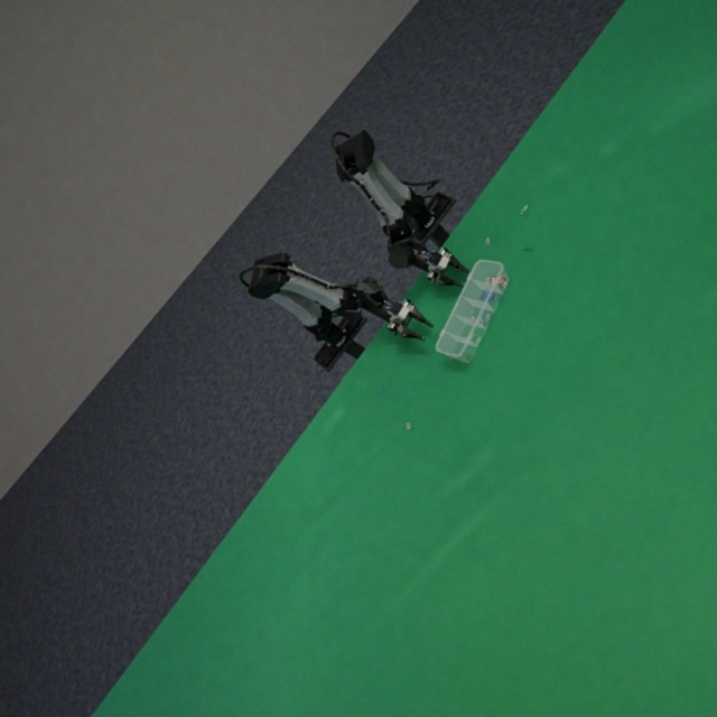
Please tell me the depth of the spot at (373, 152) as seen from the camera.
1.64 m
If I drew a straight line from the clear compartment box at (475, 294) to the spot at (456, 282), how long would it be?
0.10 m
From where this photo was taken, how far away is the clear compartment box at (475, 294)?
1.62 m
